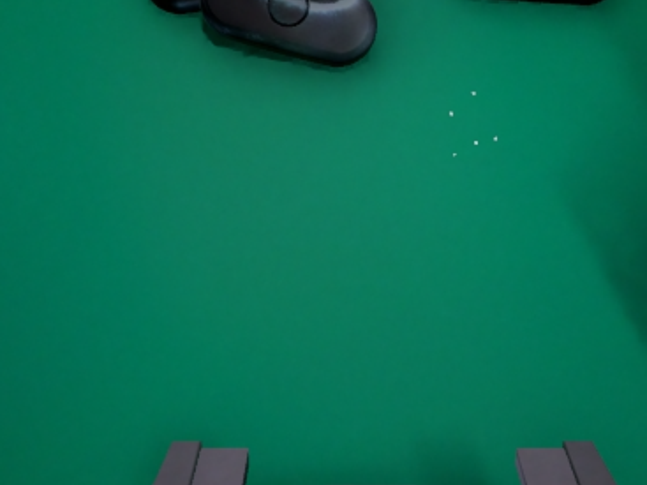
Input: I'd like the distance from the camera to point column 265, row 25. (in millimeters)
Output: 223
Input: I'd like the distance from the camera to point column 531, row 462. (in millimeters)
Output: 139
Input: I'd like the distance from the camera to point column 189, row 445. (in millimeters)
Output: 143
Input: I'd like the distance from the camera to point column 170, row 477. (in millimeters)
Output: 136
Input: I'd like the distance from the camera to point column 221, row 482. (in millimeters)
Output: 136
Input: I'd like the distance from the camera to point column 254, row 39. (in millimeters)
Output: 224
